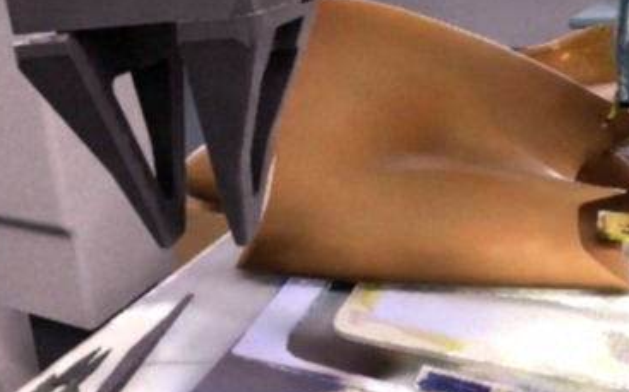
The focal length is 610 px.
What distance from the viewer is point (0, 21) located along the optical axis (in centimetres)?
54.4

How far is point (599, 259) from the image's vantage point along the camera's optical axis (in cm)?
44.2

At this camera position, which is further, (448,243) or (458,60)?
(458,60)

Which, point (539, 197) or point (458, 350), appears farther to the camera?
point (539, 197)

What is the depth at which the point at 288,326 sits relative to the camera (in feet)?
1.272

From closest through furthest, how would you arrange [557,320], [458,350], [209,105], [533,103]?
[209,105], [458,350], [557,320], [533,103]

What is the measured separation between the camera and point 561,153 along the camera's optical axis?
1.531 ft

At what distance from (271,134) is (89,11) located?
0.071 metres

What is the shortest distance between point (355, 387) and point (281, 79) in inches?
7.84

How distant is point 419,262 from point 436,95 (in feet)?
0.472

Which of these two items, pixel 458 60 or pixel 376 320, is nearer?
pixel 376 320

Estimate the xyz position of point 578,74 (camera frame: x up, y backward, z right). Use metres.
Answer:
(0.177, -0.907, 0.377)

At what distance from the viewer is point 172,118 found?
0.200 m

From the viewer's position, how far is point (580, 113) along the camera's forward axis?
493 mm

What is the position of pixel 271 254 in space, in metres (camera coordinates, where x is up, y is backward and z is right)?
(-0.039, -0.417, -0.030)

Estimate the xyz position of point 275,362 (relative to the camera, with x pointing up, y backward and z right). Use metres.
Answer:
(-0.094, -0.354, -0.023)

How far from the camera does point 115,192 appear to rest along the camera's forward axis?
66.5 cm

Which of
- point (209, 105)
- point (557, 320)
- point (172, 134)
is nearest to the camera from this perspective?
point (209, 105)

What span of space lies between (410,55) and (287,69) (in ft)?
1.019

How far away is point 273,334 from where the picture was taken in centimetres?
38.0

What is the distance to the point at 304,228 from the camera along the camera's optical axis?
0.403m

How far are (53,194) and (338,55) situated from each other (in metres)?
0.327
